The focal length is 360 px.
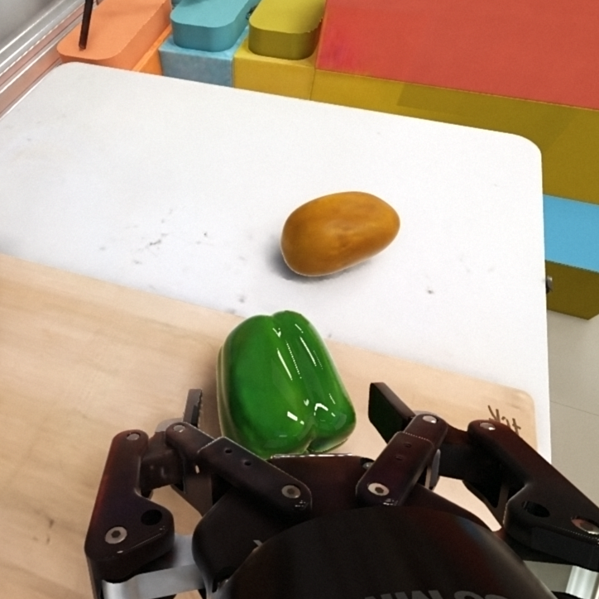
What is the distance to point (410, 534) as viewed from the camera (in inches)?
2.72

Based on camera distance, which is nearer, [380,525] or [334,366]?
[380,525]

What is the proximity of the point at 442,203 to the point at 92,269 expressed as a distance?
338mm

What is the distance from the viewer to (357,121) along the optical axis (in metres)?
0.455

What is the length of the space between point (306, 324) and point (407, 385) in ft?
0.321

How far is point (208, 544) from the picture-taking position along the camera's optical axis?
3.48 inches

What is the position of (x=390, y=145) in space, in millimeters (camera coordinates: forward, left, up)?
(438, -81, 162)

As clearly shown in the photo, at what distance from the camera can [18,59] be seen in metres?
0.529

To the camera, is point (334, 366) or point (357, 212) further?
point (357, 212)

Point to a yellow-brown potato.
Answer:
(322, 241)

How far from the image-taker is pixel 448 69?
66.2 centimetres

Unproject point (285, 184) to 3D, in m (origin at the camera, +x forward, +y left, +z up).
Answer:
(0.385, 0.027, 0.115)

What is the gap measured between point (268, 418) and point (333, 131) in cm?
36.6

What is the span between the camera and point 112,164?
1.203 feet

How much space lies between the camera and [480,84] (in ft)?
2.214

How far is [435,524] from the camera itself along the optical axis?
0.241ft

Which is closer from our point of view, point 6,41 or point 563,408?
point 6,41

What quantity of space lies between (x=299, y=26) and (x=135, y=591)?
796 mm
